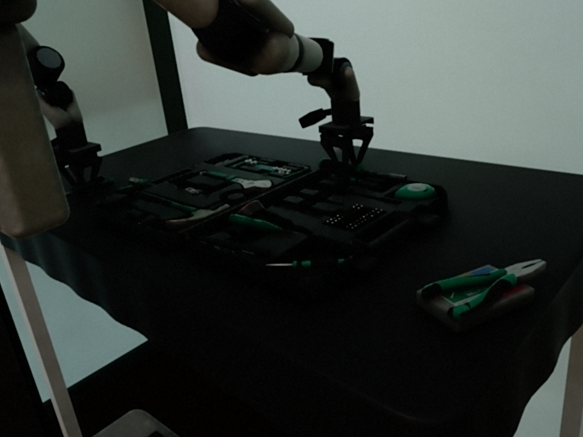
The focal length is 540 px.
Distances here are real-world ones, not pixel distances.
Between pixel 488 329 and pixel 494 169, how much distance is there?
1.758 feet

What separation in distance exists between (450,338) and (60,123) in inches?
33.46

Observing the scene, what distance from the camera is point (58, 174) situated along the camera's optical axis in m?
0.77

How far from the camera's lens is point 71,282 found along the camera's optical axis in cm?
98.5

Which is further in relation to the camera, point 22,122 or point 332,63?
point 332,63

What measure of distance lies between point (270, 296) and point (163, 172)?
64.4cm

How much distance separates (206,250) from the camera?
0.78 meters

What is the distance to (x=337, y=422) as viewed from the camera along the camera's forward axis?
1.819ft

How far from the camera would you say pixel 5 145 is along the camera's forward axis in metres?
0.70

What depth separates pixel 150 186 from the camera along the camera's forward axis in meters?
1.06

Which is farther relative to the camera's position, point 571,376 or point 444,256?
point 571,376

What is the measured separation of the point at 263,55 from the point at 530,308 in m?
0.46

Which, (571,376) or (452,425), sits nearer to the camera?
(452,425)

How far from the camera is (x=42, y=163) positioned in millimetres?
741

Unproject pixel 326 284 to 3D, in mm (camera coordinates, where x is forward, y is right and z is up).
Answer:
(668, 43, -82)

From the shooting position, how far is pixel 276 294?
0.70m

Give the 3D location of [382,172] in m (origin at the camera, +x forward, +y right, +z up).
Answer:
(1.092, 0.184, 0.092)

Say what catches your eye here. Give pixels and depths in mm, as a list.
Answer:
- green handled combination pliers (522, 272): 629 mm
- screwdriver (323, 262): 707 mm
- green tape measure (410, 193): 868 mm
- adjustable wrench (233, 180): 1040 mm
